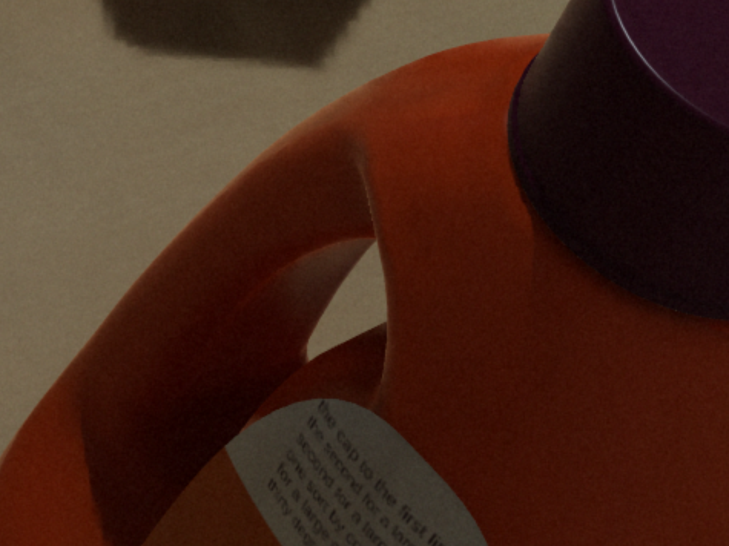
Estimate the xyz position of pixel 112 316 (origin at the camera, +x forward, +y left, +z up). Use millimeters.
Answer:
(1366, 54, -9)

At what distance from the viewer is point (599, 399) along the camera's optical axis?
1.226 meters

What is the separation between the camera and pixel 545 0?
5.306ft

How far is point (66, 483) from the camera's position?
137.7 centimetres

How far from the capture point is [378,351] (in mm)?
1293

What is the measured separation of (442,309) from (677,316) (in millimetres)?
47

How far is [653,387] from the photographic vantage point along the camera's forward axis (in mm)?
1226

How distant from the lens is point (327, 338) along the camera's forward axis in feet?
4.974

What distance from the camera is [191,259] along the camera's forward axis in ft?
4.379

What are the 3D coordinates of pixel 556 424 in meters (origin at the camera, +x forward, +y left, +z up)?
(1.229, -0.037, -0.029)

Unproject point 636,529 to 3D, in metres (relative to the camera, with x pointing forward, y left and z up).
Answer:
(1.236, -0.053, -0.050)

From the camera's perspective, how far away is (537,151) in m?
1.223

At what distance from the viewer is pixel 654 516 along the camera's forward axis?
123.6 cm
